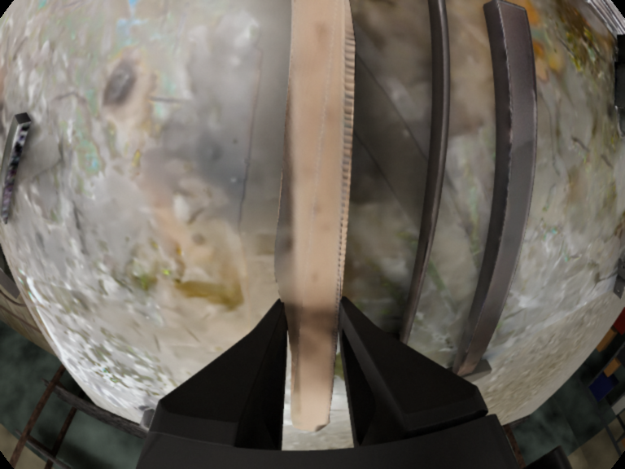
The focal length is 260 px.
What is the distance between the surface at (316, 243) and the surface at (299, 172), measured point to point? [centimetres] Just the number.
2.7
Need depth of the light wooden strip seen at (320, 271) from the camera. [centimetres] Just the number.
9.9
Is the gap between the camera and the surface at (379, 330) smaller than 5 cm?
no
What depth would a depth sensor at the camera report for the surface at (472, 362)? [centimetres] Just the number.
21.3
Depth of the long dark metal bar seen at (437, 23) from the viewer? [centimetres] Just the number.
8.9
